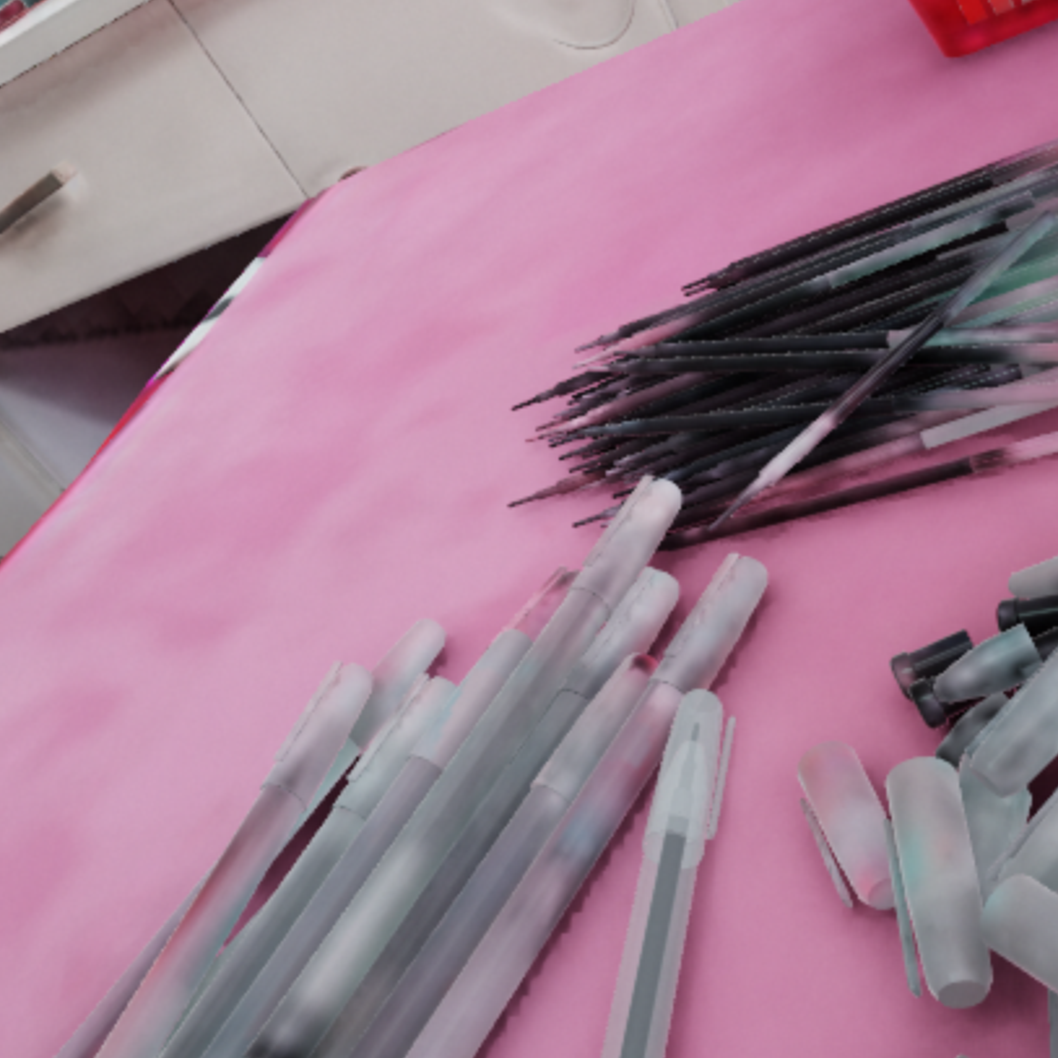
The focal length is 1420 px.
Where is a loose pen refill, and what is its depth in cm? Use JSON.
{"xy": [757, 344], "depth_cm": 34.2}
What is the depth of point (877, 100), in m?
0.46
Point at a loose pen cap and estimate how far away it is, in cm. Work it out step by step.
Pixel: (934, 872)
Edges: (915, 756), (955, 1008)
Apparent size = sqrt((955 - 915)^2 + (1008 - 756)^2) = 255 px
Actual size: about 3.8 cm
Depth = focal length * actual size / apparent size = 1420 * 3.8 / 255 = 21.2 cm
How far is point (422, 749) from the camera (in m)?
0.28
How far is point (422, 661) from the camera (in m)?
0.33
